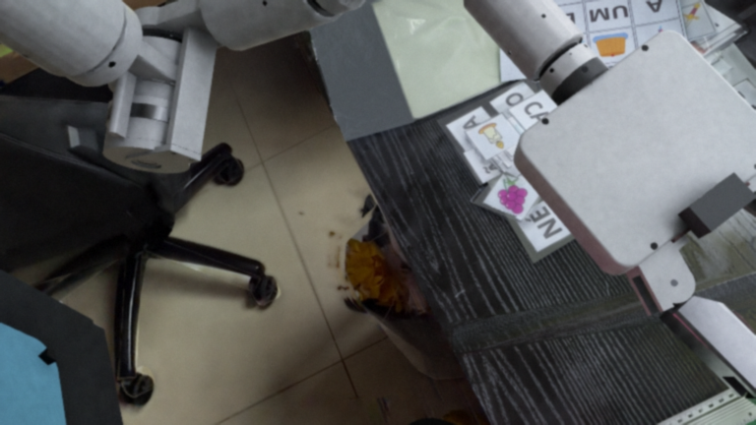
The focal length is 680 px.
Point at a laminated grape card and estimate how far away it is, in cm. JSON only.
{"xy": [515, 197], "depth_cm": 74.6}
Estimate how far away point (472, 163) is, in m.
0.782
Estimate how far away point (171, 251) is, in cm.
164.1
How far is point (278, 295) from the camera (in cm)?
161.7
